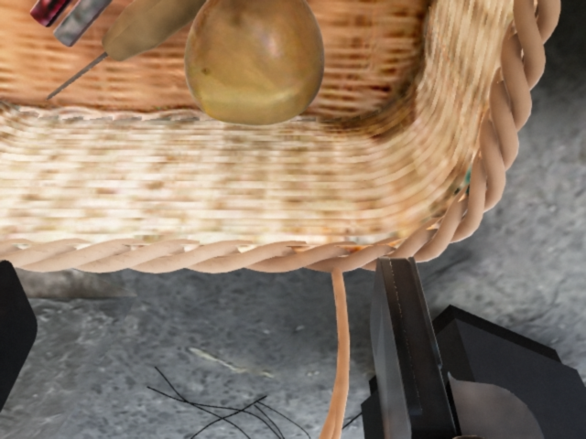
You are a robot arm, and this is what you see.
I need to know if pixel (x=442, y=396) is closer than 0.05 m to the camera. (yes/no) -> No
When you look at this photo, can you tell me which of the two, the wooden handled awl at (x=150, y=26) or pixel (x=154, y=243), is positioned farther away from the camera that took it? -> wooden handled awl at (x=150, y=26)
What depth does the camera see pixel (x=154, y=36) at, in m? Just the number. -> 0.233
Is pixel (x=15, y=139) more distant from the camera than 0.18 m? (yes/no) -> Yes
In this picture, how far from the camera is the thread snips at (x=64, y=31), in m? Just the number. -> 0.237
